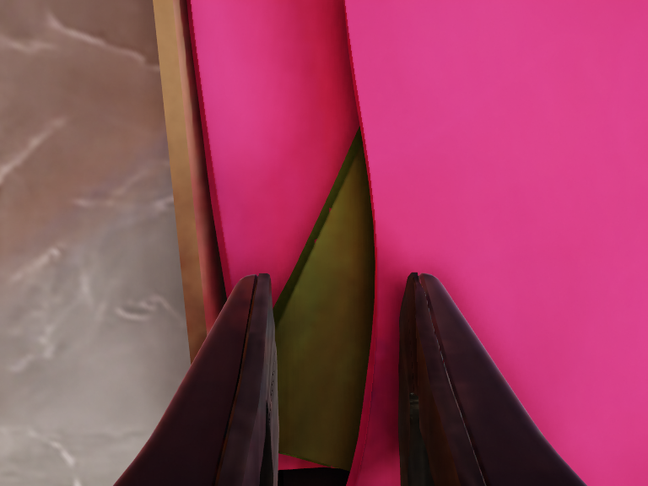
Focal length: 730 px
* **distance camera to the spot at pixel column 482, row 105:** 9.6 centimeters
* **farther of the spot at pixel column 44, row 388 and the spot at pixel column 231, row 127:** the spot at pixel column 44, row 388
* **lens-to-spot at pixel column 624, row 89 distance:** 9.2 centimeters
